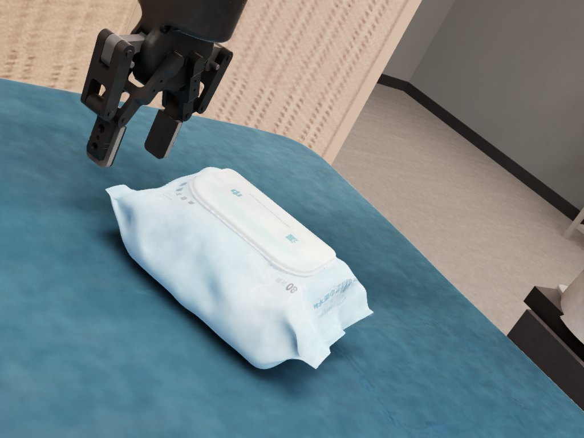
**Question:** So is the pale blue wipe pack located at column 220, row 254 further from the camera than 99 centimeters, would you say? True or false?
**Answer:** false

**Question:** From this vantage point, how far off is the spot at pixel column 30, row 281? Tell me briefly.
**Answer:** The range from the camera to the spot at pixel column 30, row 281 is 45.8 centimeters.

**Question:** How far is the spot at pixel column 275, row 98 from where the picture was taken? Tell me briefly.
**Answer:** The z-distance from the camera to the spot at pixel column 275, row 98 is 128.0 centimeters.

